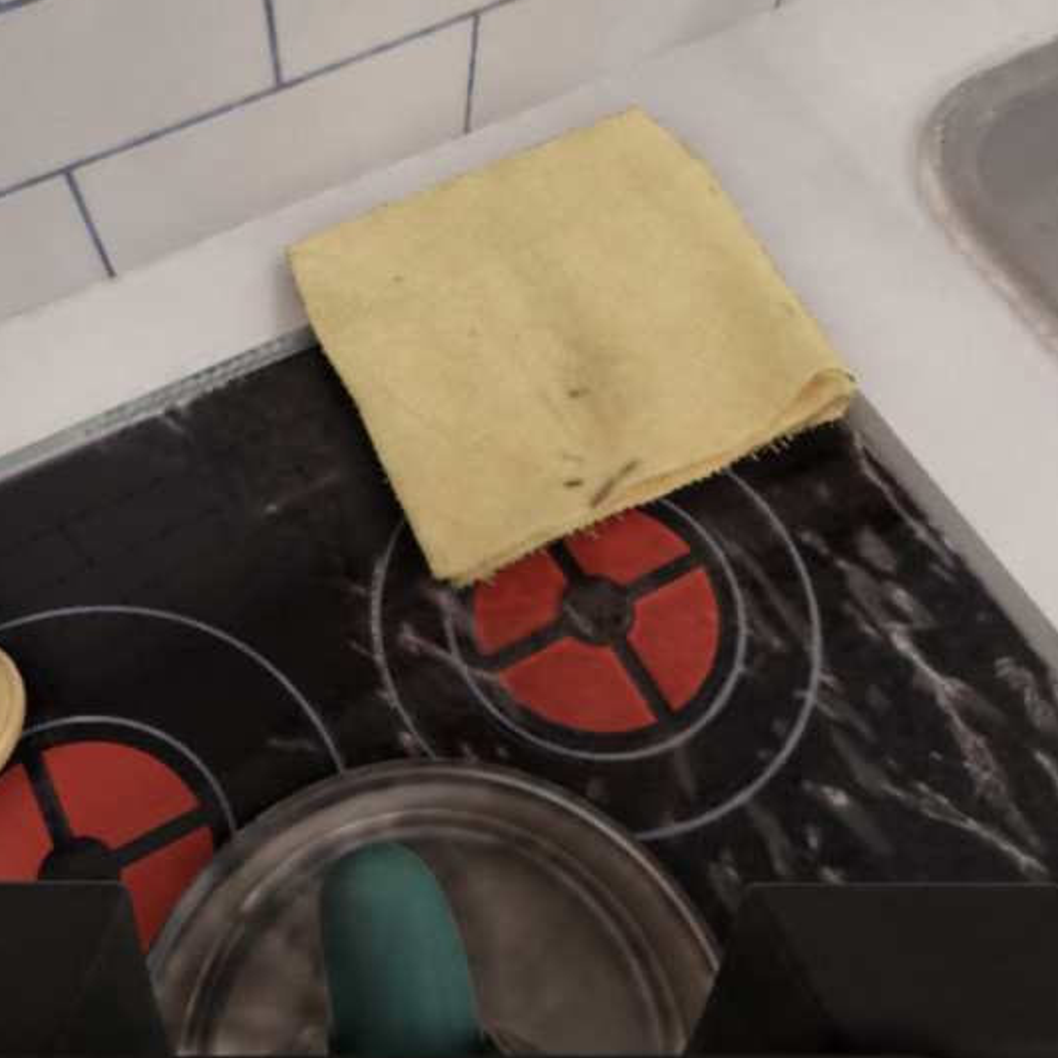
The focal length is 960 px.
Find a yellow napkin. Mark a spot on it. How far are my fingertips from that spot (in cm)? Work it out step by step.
Where the fingertips would meet: pixel (397, 1051), depth ≈ 14.8 cm
Yellow napkin: pixel (494, 291), depth ≈ 21.8 cm
Forward = object depth - fingertip depth = 21.8 - 14.8 = 7.0 cm
Right of the fingertips ≈ 2.2 cm
Down from the fingertips ≈ -13.6 cm
Distance = √(forward² + right² + down²) = √(7.0² + 2.2² + (-13.6)²) = 15.5 cm
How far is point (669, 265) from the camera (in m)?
0.224
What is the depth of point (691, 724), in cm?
18.9
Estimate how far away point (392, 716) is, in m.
0.190
